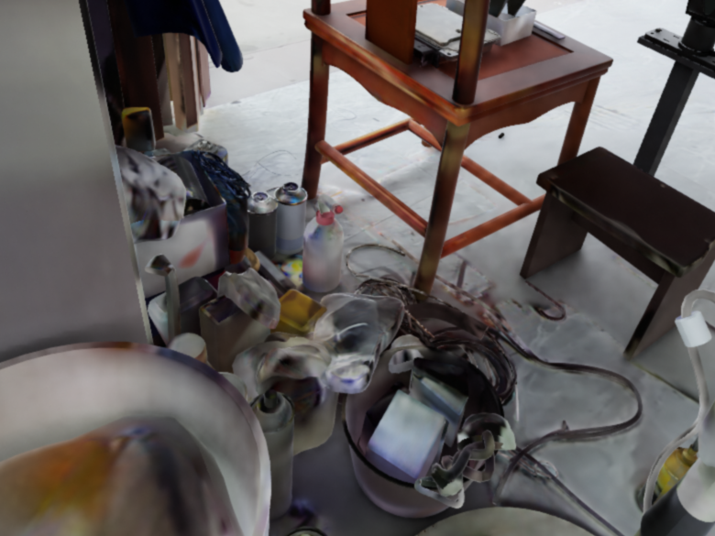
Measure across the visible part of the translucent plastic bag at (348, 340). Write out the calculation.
Actual span ≈ 10.9 cm
Endpoints: (313, 334), (384, 348)
Span in pixels = √((384 − 313)² + (348 − 334)²) = 72 px
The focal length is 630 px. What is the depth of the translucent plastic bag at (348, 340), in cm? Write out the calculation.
Distance from the camera = focal length × actual span ÷ span in pixels = 630 × 10.9 ÷ 72 = 95.4 cm
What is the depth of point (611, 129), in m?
1.912
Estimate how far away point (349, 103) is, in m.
1.768
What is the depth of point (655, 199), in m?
1.172
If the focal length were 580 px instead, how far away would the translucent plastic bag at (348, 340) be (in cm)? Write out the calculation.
Distance from the camera = focal length × actual span ÷ span in pixels = 580 × 10.9 ÷ 72 = 87.8 cm
